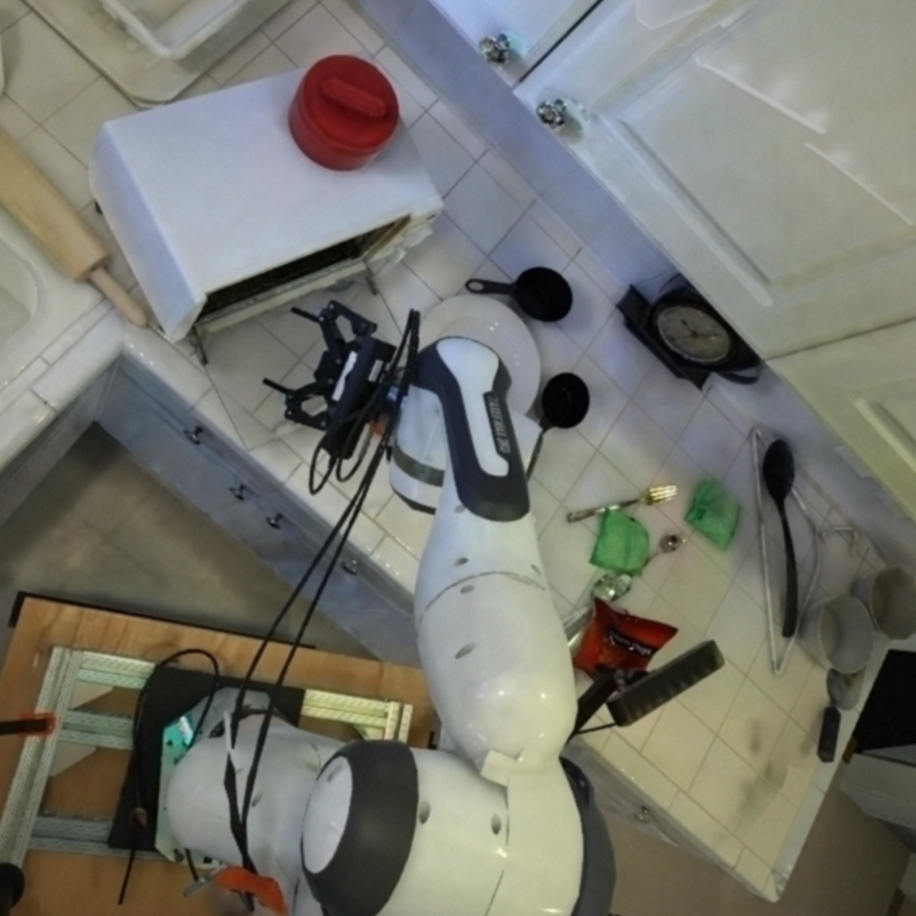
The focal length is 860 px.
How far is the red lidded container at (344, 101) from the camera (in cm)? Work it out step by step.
True size: about 13.2 cm
Edges: (318, 164), (369, 63)
Size in pixels = sqrt((369 - 318)^2 + (164 - 63)^2) = 113 px
Distance = focal length * true size / size in pixels = 860 * 13.2 / 113 = 100.5 cm
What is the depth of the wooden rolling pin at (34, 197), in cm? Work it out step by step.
True size: about 5.7 cm
Edges: (14, 216), (49, 184)
Size in pixels = sqrt((49 - 14)^2 + (216 - 184)^2) = 47 px
Distance = focal length * true size / size in pixels = 860 * 5.7 / 47 = 104.3 cm
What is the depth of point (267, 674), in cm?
123.1
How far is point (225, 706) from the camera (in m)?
1.094
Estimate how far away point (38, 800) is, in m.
1.055
